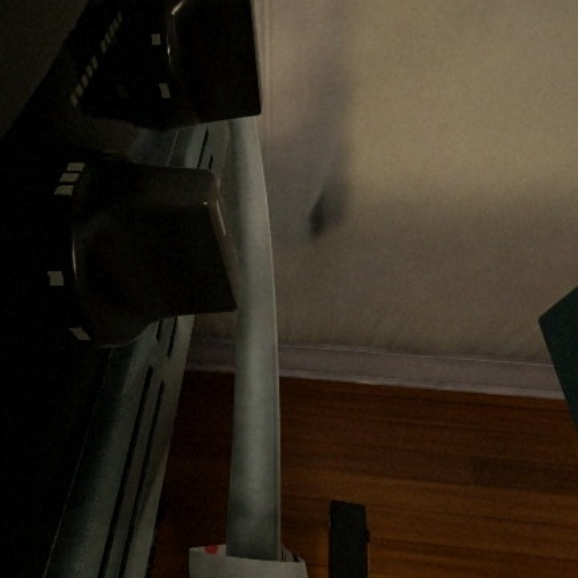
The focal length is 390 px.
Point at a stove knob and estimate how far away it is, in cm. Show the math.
Pixel: (197, 23)
Edge pixels: (134, 54), (257, 43)
Apparent size = sqrt((257 - 134)^2 + (54 - 43)^2) = 123 px
Physical size ≈ 4.4 cm
Depth = focal length * physical size / apparent size = 390 * 4.4 / 123 = 14.0 cm
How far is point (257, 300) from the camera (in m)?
0.15
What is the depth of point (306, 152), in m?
0.42
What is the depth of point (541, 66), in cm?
32.1
